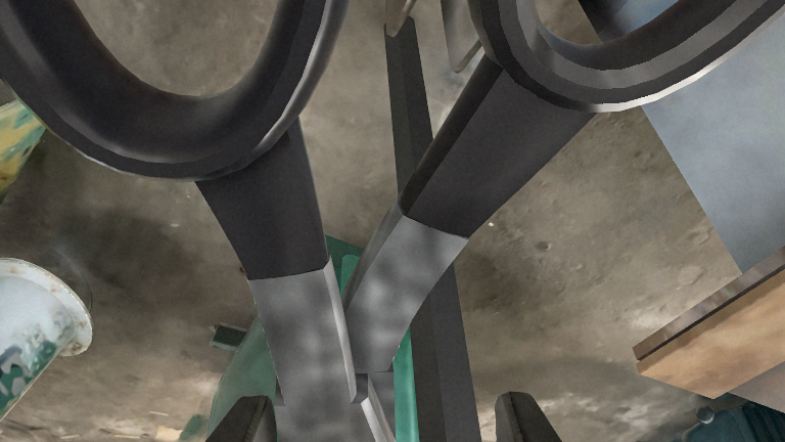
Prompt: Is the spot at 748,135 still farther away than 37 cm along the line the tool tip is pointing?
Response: No.

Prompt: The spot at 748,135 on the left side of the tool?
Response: No.

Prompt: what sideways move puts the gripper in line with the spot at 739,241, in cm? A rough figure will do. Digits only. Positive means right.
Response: 14

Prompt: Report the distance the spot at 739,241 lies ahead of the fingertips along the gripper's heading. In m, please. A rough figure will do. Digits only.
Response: 0.13

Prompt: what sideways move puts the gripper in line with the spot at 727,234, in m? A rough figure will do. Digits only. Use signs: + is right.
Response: 0.13

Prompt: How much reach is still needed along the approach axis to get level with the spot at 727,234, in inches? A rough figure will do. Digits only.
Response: 5

